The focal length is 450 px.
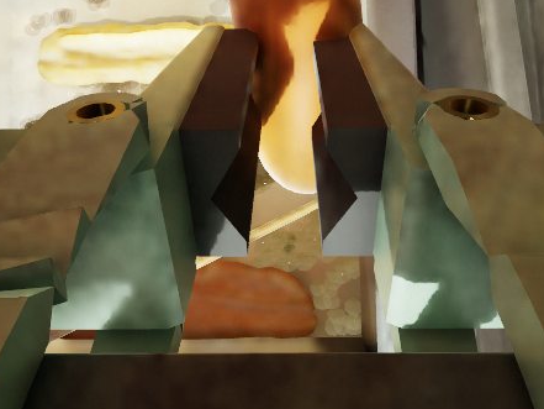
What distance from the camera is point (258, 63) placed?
0.311 ft

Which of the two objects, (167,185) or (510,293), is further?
(167,185)

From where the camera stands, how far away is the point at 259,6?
0.291 ft

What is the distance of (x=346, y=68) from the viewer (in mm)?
73

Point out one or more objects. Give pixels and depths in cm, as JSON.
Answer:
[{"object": "long wooden stick", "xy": [274, 223], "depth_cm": 36.5}]

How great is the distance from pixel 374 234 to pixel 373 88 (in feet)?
0.071

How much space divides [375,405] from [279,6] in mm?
79

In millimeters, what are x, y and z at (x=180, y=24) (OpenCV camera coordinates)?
(-107, -211, 510)

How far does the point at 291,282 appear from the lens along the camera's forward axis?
51.0 centimetres

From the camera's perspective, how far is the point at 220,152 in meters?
0.058

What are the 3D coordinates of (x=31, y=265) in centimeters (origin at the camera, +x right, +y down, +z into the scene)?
(-1.5, 0.4, 2.9)

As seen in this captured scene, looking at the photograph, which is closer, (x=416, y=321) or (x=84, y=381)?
(x=84, y=381)

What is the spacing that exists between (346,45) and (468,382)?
0.231ft

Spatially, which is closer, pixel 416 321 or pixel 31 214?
pixel 31 214

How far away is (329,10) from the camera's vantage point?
0.085 metres

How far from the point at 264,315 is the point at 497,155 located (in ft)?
1.613

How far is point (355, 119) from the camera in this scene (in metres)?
0.057

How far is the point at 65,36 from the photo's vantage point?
20.20 inches
